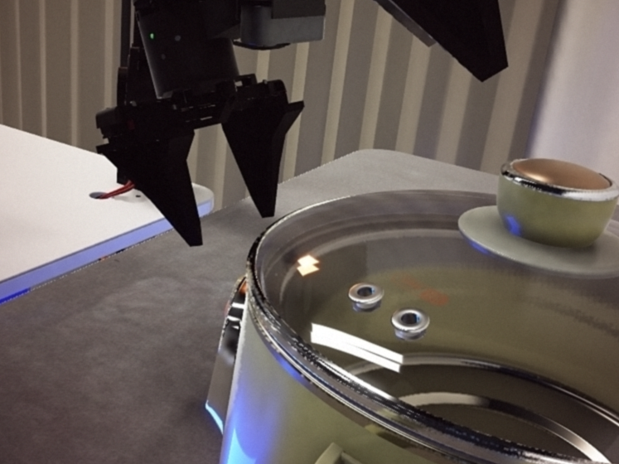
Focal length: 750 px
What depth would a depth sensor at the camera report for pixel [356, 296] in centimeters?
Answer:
26 cm
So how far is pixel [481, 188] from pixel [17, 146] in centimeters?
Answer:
57 cm
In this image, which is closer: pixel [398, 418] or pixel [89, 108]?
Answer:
pixel [398, 418]
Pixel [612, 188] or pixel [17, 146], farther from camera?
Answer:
pixel [17, 146]
